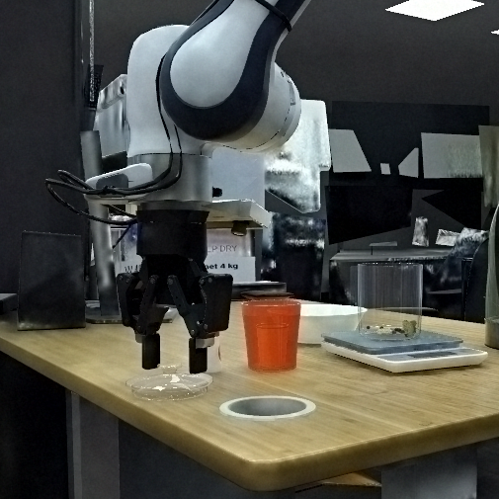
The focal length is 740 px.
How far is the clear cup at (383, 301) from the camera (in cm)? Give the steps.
Real size ≈ 8.5 cm
Edges: (357, 301), (421, 301)
Apparent size = 421 - 357 = 64 px
Depth = focal length * real size / apparent size = 740 * 8.5 / 64 = 98.3 cm
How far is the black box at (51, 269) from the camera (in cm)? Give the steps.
Real size ≈ 17.1 cm
Edges: (51, 233), (51, 330)
Apparent size = 330 - 233 = 97 px
Depth = focal length * real size / apparent size = 740 * 17.1 / 97 = 130.5 cm
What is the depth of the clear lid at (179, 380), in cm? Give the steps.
Real size ≈ 9.1 cm
Edges: (125, 384), (212, 378)
Apparent size = sqrt((212 - 125)^2 + (384 - 378)^2) = 87 px
Depth = focal length * real size / apparent size = 740 * 9.1 / 87 = 77.4 cm
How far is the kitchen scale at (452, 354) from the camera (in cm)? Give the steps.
Real size ≈ 21.0 cm
Edges: (328, 351), (482, 351)
Apparent size = 482 - 328 = 154 px
Depth = focal length * real size / apparent size = 740 * 21.0 / 154 = 100.9 cm
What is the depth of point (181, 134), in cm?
73.7
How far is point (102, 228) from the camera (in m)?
1.419
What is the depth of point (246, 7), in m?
0.630
